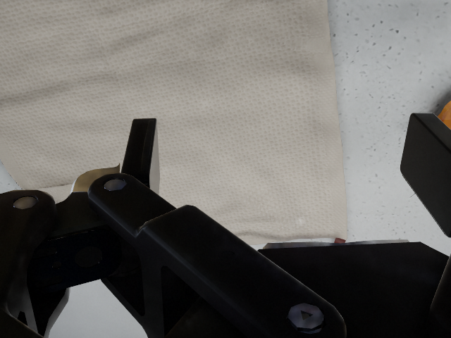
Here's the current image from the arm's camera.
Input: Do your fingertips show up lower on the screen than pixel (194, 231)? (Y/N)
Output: N.
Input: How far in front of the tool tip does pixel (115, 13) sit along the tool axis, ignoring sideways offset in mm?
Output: Roughly 296 millimeters.
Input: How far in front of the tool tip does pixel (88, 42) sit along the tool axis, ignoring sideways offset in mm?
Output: Roughly 303 millimeters.
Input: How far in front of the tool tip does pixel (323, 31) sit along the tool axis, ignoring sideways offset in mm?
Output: Roughly 268 millimeters.
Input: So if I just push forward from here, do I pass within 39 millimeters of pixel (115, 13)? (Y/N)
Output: N.
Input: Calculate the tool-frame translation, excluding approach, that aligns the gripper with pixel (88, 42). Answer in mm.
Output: 117 millimeters left / 52 millimeters down.
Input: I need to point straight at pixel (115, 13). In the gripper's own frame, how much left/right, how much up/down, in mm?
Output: 91 millimeters left / 26 millimeters down.
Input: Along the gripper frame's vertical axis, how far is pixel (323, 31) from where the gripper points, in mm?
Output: 37 millimeters down.
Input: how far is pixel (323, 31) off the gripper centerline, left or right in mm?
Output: 81 millimeters right.
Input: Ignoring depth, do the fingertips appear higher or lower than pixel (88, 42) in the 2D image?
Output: Lower.
